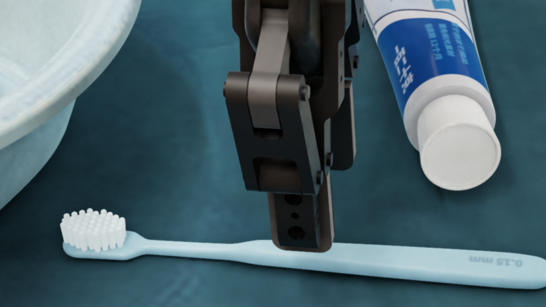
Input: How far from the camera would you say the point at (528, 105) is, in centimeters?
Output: 89.5 centimeters.
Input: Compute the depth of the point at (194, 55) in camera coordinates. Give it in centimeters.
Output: 93.9 centimeters.
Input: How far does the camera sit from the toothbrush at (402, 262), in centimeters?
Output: 81.1 centimeters.
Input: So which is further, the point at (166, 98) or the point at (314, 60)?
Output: The point at (166, 98).
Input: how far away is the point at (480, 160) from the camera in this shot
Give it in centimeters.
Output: 83.1 centimeters.
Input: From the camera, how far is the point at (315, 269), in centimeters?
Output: 81.9 centimeters.
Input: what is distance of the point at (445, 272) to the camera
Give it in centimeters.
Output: 80.7 centimeters.
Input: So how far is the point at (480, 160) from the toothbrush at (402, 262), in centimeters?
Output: 5.3 centimeters.
